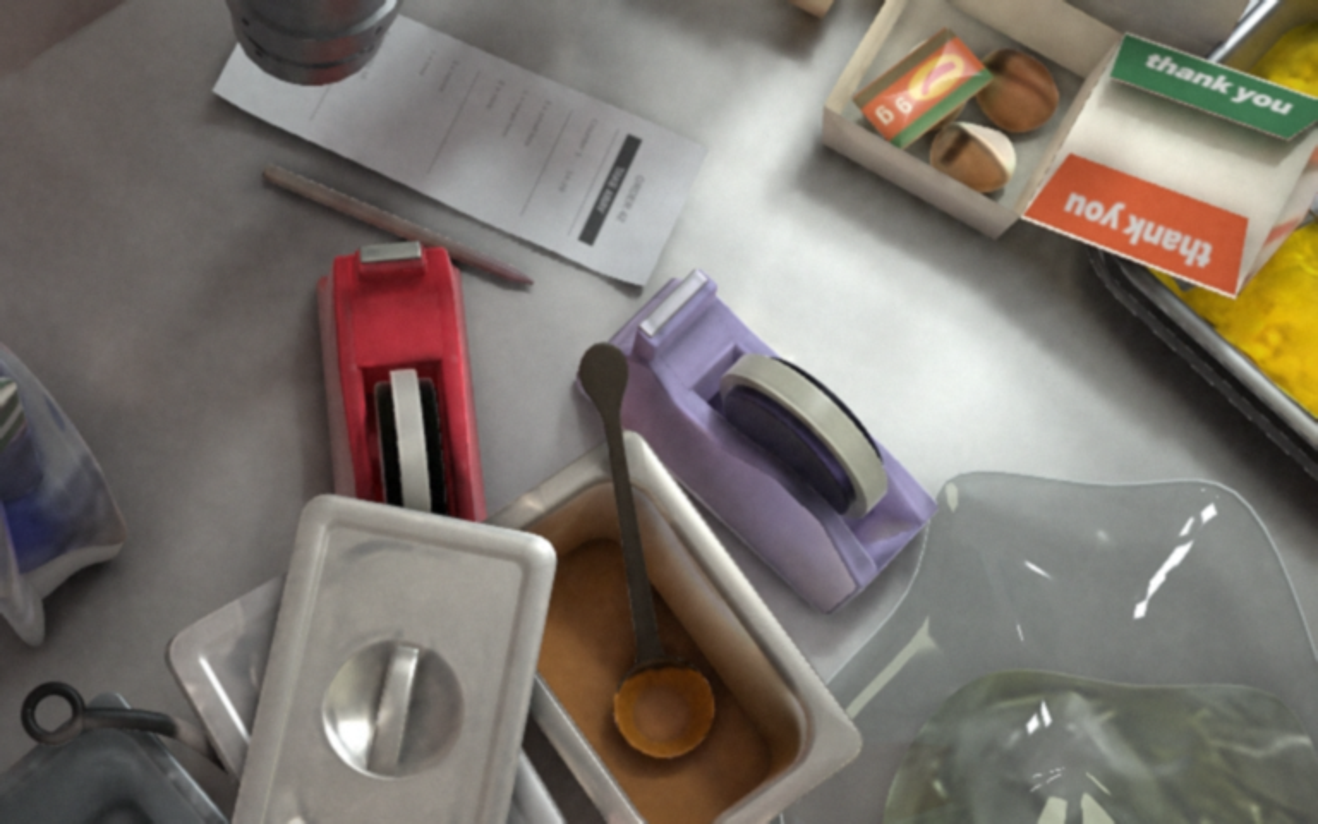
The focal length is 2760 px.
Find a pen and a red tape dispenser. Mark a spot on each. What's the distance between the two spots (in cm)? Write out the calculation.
Pen: pixel (465, 253), depth ≈ 133.4 cm
Red tape dispenser: pixel (374, 301), depth ≈ 127.0 cm
Offset in the image plane ≈ 4.5 cm
Depth offset = 133.4 - 127.0 = 6.4 cm
Straight-line distance = sqrt(offset in the image plane^2 + depth offset^2) = sqrt(4.5^2 + 6.4^2) = 7.8 cm
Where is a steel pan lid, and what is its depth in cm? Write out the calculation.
Pixel: (426, 636)
Edge pixels: (269, 655), (528, 707)
Size in pixels = sqrt((528 - 269)^2 + (707 - 655)^2) = 264 px
Real size ≈ 11.1 cm
Distance = focal length * real size / size in pixels = 2760 * 11.1 / 264 = 116.0 cm
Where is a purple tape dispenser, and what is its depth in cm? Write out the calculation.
Pixel: (692, 352)
Edge pixels: (630, 319), (888, 562)
Size in pixels = sqrt((888 - 630)^2 + (562 - 319)^2) = 354 px
Real size ≈ 16.6 cm
Distance = focal length * real size / size in pixels = 2760 * 16.6 / 354 = 129.4 cm
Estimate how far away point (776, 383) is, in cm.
122.2
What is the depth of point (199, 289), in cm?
132.6
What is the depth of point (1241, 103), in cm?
130.8
